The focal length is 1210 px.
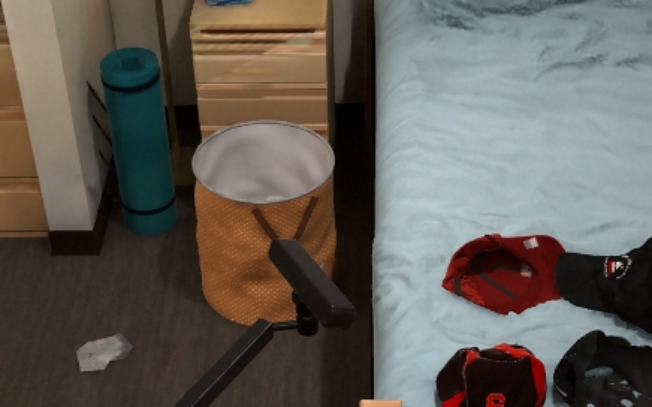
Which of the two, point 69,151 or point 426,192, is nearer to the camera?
point 426,192

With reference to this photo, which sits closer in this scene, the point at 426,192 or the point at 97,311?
the point at 426,192

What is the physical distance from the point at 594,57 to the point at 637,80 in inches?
6.50

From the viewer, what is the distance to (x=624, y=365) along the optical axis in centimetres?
209.6

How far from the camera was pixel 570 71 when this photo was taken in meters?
2.89

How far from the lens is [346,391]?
318.6cm

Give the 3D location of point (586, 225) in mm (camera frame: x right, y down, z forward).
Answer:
(527, 44, 2453)

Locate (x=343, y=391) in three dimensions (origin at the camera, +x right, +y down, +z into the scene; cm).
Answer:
(4.5, 49.6, 318.7)

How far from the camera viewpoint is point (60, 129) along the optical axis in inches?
133.21

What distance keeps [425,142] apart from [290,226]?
0.62m

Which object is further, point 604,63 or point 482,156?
point 604,63

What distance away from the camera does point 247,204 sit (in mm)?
3128

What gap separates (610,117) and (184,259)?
4.688 feet

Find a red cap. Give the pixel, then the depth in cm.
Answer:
[476, 274], 232.7 cm

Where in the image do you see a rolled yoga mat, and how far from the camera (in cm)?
(148,150), 353.7 cm

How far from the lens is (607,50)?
9.867 feet

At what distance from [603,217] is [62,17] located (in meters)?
1.59

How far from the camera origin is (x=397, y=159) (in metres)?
2.65

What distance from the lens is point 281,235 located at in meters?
3.20
